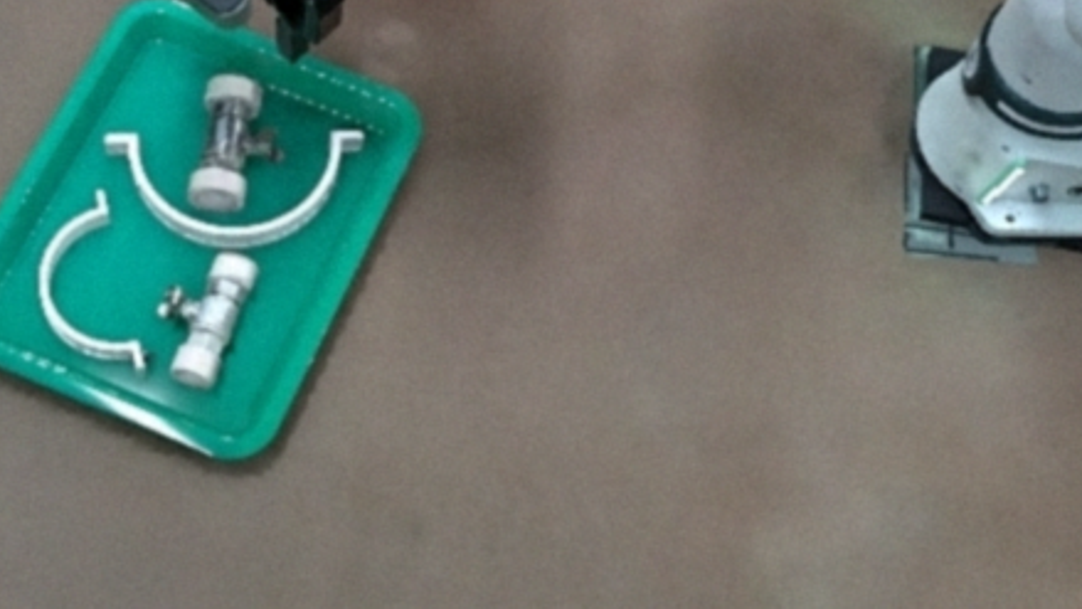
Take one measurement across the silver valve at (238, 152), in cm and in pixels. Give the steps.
Real span ≈ 10.8 cm
Endpoints: (227, 214), (252, 81)
Span in the image = √((252 − 227)² + (214 − 81)²) = 135 px
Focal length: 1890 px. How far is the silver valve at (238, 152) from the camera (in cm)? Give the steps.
Depth = focal length × real span ÷ span in the image = 1890 × 10.8 ÷ 135 = 151.2 cm
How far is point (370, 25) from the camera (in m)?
1.597
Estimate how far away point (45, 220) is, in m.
1.462
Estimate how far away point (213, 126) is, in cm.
148.7
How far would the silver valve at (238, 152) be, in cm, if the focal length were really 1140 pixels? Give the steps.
Depth = focal length × real span ÷ span in the image = 1140 × 10.8 ÷ 135 = 91.2 cm
